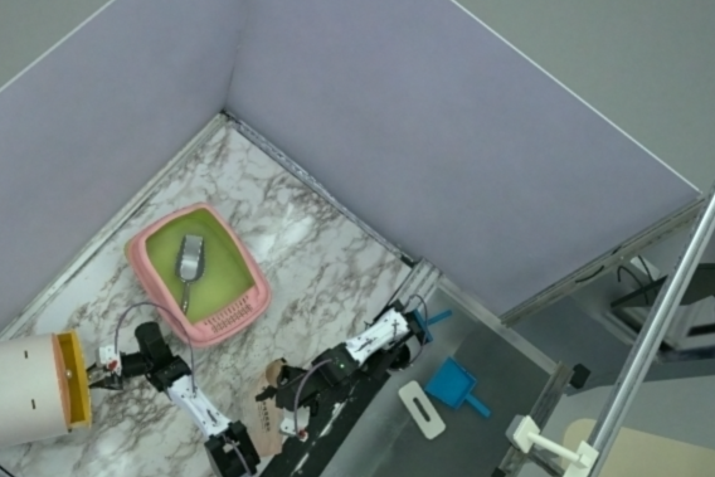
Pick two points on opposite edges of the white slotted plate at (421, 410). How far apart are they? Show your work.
Real size ≈ 16.5 cm
Endpoints: (405, 385), (437, 435)
Size in the image = √((437 - 405)² + (435 - 385)²) = 59 px
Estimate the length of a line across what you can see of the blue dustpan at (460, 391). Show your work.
Real size ≈ 19.0 cm
Endpoints: (436, 373), (490, 414)
Size in the image = √((490 - 436)² + (414 - 373)²) = 68 px
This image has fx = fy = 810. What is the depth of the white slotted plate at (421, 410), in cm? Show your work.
Distance from the camera = focal length × real size / size in the image = 810 × 16.5 / 59 = 226.5 cm
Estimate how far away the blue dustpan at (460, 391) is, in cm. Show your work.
Distance from the camera = focal length × real size / size in the image = 810 × 19.0 / 68 = 226.3 cm
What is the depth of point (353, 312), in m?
2.315
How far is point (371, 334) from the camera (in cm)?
178.4
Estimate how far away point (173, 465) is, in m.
2.048
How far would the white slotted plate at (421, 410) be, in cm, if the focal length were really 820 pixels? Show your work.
Distance from the camera = focal length × real size / size in the image = 820 × 16.5 / 59 = 229.3 cm
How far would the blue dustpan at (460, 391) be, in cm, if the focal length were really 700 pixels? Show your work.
Distance from the camera = focal length × real size / size in the image = 700 × 19.0 / 68 = 195.6 cm
